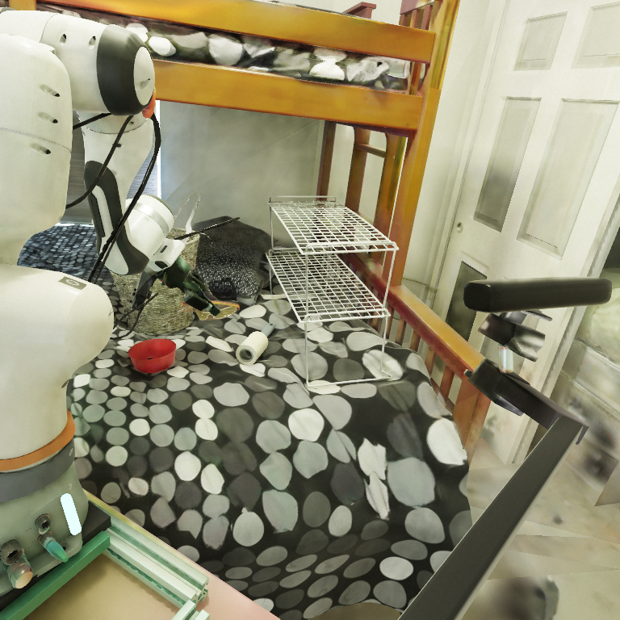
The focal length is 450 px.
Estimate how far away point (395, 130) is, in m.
1.514
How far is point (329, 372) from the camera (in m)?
1.253
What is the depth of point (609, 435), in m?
1.888
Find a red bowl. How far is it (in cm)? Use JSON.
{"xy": [164, 349], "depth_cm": 122.8}
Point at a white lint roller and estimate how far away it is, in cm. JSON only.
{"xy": [249, 356], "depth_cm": 127.1}
